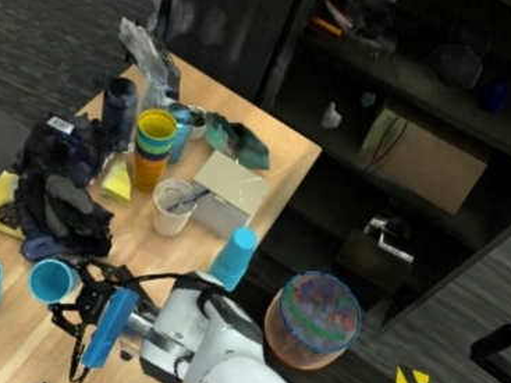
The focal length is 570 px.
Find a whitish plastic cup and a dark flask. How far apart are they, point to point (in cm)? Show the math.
Whitish plastic cup: at (176, 197), depth ≈ 138.2 cm
Dark flask: at (113, 110), depth ≈ 136.5 cm
Gap across the image ≈ 25.5 cm
Depth gap = 138.2 - 136.5 = 1.7 cm
Total distance = sqrt(gap across the image^2 + depth gap^2) = sqrt(25.5^2 + 1.7^2) = 25.6 cm
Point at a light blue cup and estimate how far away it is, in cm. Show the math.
Location: (42, 284)
Edges: (32, 295), (68, 267)
Apparent size = sqrt((68 - 32)^2 + (295 - 267)^2) = 46 px
Actual size ≈ 7.9 cm
Depth = focal length * actual size / apparent size = 570 * 7.9 / 46 = 97.9 cm
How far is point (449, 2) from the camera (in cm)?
190.4
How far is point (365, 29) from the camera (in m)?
1.765
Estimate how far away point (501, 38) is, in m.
1.896
